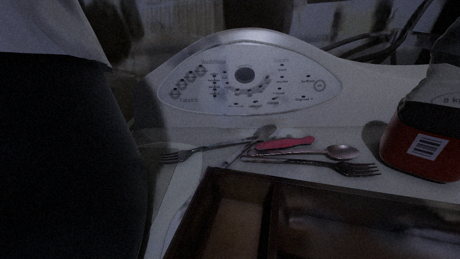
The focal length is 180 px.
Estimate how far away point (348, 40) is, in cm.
52.6
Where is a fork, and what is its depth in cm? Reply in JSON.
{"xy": [185, 154], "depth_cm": 28.2}
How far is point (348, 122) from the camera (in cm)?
34.0
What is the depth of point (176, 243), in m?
0.136
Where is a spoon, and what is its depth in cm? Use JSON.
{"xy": [272, 131], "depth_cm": 32.9}
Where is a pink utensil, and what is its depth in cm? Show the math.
Location: (288, 143)
Edge pixels: (254, 146), (314, 138)
Size in pixels = sqrt((314 - 254)^2 + (146 - 138)^2) = 61 px
True size ≈ 10.4 cm
Distance from the camera = focal length * true size / size in pixels = 180 * 10.4 / 61 = 30.7 cm
